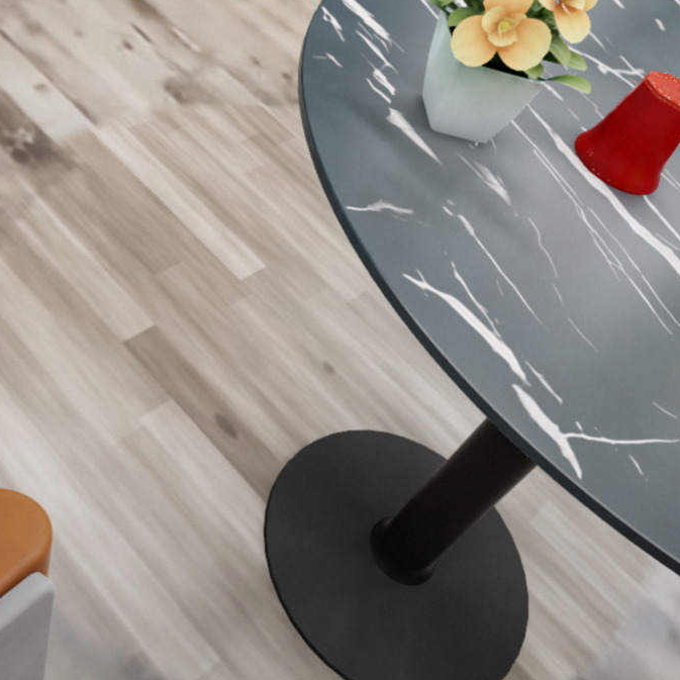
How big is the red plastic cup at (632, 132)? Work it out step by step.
Actual span ≈ 9.5 cm
Opposite edges: (605, 183), (665, 73)
Span in the image = sqrt((665 - 605)^2 + (183 - 73)^2) = 125 px
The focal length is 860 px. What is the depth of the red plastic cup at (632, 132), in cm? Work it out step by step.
Distance = focal length * actual span / span in the image = 860 * 9.5 / 125 = 65.4 cm
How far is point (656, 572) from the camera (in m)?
1.335
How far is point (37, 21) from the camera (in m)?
1.845
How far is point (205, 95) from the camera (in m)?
1.842
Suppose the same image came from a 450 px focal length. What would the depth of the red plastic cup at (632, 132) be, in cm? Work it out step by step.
Distance = focal length * actual span / span in the image = 450 * 9.5 / 125 = 34.2 cm
